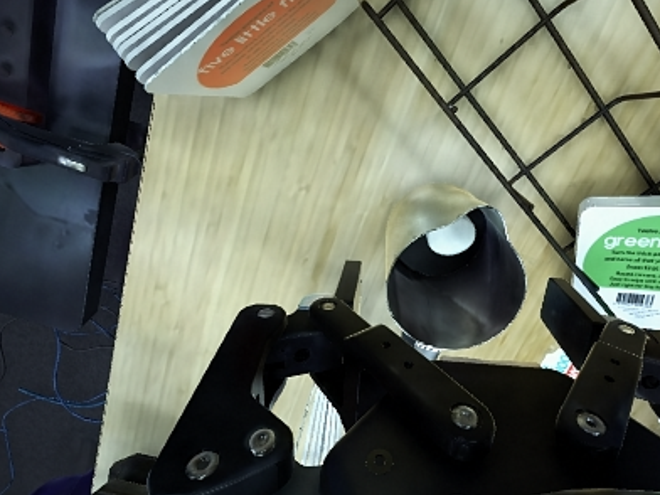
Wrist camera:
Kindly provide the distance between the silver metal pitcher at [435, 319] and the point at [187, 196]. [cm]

Estimated: 18.8 cm.

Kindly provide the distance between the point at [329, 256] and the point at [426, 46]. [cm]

Estimated: 15.6 cm.

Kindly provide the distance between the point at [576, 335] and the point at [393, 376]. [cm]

Estimated: 8.7 cm.

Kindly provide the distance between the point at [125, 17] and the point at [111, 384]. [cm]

Estimated: 30.6 cm.

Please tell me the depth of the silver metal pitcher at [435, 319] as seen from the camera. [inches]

Approximately 7.9 in.

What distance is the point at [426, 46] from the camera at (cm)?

Its depth is about 19.6 cm.

